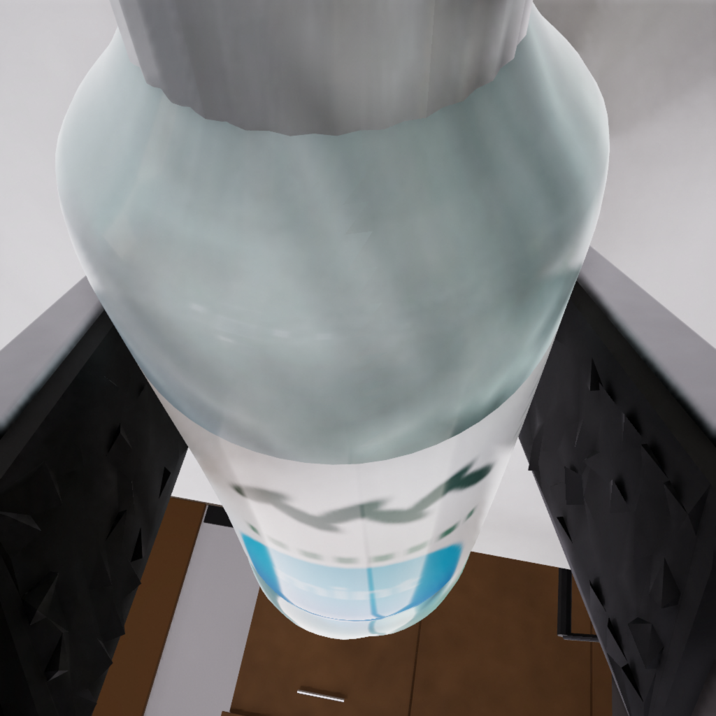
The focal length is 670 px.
the clear small bottle at (373, 356) ↔ point (659, 75) distance ... 0.098 m
point (621, 100) ↔ point (391, 602) distance ... 0.091 m
point (712, 259) ↔ point (710, 295) distance ... 0.013 m
point (286, 433) ↔ point (475, 414) distance ... 0.014 m
point (621, 100) vs point (475, 414) nearer camera ... point (475, 414)
the clear small bottle at (373, 356) depth (from camera) ... 0.039 m
point (710, 295) distance to camera ... 0.154 m
